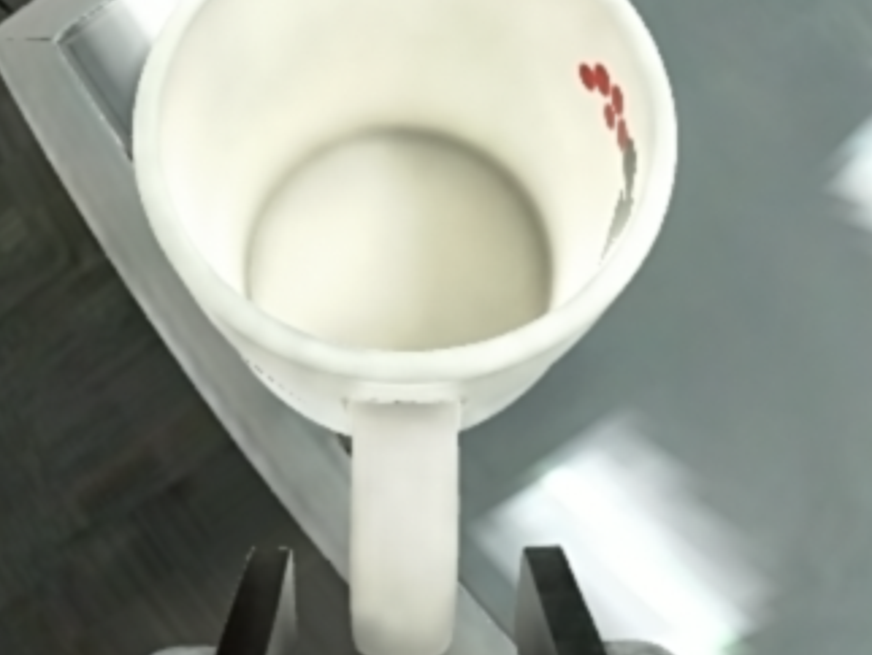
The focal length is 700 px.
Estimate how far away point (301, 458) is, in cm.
19.0
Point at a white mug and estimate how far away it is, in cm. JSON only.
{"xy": [353, 155], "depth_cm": 21.1}
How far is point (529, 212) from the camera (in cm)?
20.4
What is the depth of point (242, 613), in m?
0.094
